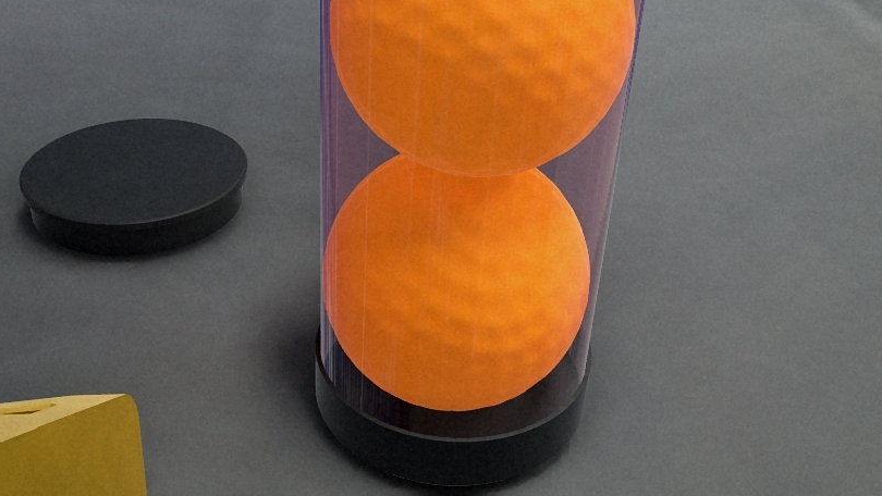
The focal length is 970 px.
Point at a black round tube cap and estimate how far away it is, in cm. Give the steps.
Location: (74, 173)
Opposite edges: (19, 187), (242, 187)
Size in the image = 242 - 19 = 223 px
Actual size ≈ 4.0 cm
Distance = focal length · actual size / size in the image = 970 · 4.0 / 223 = 17.4 cm
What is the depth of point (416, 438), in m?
0.129
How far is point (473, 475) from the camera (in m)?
0.132
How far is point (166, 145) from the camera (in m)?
0.196
